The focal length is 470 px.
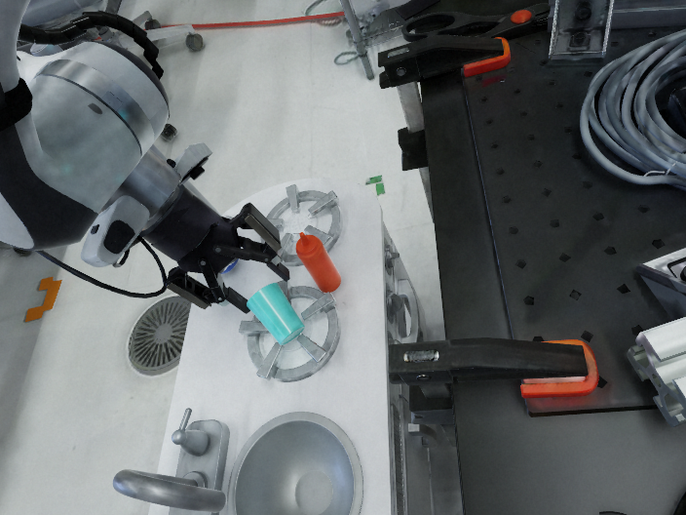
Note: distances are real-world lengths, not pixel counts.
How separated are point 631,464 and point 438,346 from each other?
109 millimetres

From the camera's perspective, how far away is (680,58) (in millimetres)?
295

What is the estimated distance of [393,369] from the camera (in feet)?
0.81

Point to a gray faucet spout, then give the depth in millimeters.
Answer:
(167, 495), 408 millimeters

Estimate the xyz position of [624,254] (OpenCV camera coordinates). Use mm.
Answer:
(166, -2, 273)

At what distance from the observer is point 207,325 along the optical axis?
684 millimetres

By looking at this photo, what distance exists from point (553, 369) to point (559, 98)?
8.49 inches

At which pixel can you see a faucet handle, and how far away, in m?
[201,445], 0.555 m

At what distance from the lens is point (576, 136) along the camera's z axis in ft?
1.07

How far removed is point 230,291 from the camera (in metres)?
0.60

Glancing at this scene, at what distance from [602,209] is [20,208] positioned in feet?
1.24

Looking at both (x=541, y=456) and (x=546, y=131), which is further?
(x=546, y=131)

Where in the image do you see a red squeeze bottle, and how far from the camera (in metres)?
(331, 276), 0.619 metres

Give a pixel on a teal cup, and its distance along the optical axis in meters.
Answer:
[269,307], 0.582 meters

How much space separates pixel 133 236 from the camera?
46.3 centimetres

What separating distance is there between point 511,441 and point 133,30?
415mm

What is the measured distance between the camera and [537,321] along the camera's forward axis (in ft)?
0.89

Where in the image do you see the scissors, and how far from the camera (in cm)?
(506, 26), 40.7 cm

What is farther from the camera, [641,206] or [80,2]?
[80,2]

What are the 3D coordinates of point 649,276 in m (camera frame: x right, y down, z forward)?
(0.165, 0.010, 0.250)

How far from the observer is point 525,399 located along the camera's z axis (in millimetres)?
253

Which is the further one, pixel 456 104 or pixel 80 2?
pixel 80 2
